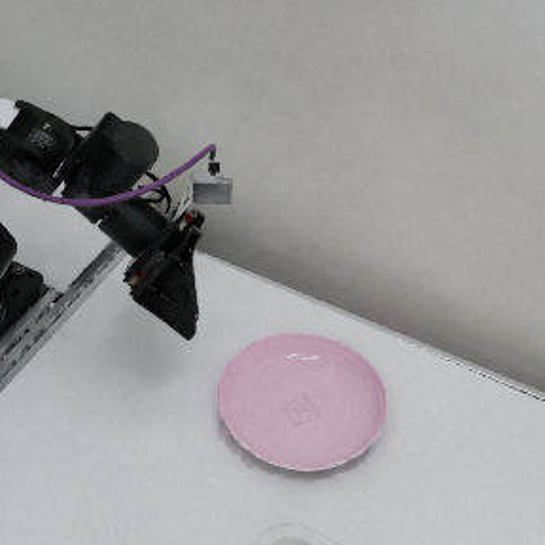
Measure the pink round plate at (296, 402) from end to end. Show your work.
Real size ≈ 19.8 cm
Edges: (218, 402), (387, 402)
Size in pixels = 387 - 218 = 169 px
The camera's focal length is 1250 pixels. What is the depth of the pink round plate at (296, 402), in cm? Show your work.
Depth = focal length · real size / size in pixels = 1250 · 19.8 / 169 = 146.4 cm
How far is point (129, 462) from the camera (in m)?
1.42
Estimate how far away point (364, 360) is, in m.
1.51
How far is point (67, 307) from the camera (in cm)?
163.4
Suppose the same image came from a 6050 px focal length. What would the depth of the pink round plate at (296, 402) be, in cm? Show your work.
Depth = focal length · real size / size in pixels = 6050 · 19.8 / 169 = 708.8 cm
